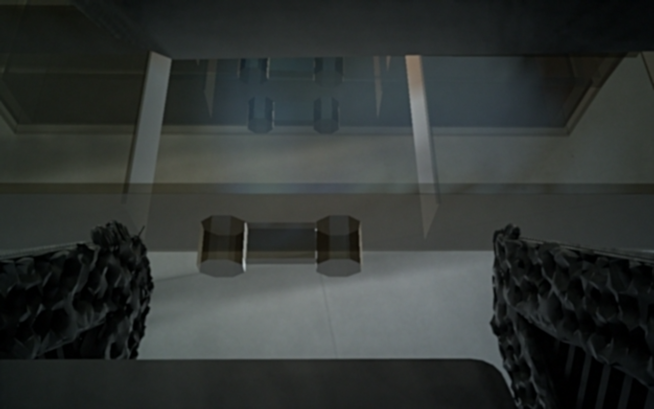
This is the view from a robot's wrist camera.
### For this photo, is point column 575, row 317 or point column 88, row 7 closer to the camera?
Point column 88, row 7.

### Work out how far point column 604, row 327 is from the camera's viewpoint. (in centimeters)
Roughly 7.3 cm.

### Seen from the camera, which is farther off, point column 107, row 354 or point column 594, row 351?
Point column 107, row 354.

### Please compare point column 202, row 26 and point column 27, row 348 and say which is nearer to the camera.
Point column 202, row 26.

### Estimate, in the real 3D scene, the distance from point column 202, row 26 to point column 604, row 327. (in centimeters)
Roughly 6.9 cm.

